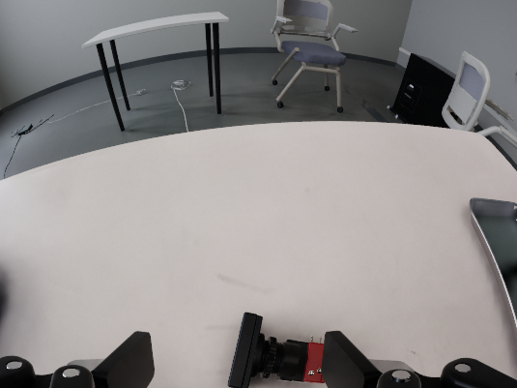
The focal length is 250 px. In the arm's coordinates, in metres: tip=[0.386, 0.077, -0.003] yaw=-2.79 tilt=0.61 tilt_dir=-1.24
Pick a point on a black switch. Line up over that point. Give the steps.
Black switch: pixel (278, 357)
Spot straight below the gripper: (238, 358)
Error right in the image ≈ 0.024 m
Error up in the image ≈ 0.001 m
Image right, in the arm's axes = (cos(yaw), sin(yaw)) = (cos(-2.79), sin(-2.79)) = (-0.939, -0.344)
Image up, in the arm's axes = (-sin(yaw), cos(yaw)) = (0.344, -0.939)
Move = error right × image right + error up × image up = 0.024 × (-0.939, -0.344) + 0.001 × (0.344, -0.939) = (-0.022, -0.009) m
Target = tip + move = (0.386, 0.077) + (-0.022, -0.009) = (0.364, 0.068) m
Distance to move = √((-0.022)² + (-0.009)²) = 0.024 m
Lined up to begin with (within 0.02 m)? 0.024 ≥ 0.02, so no
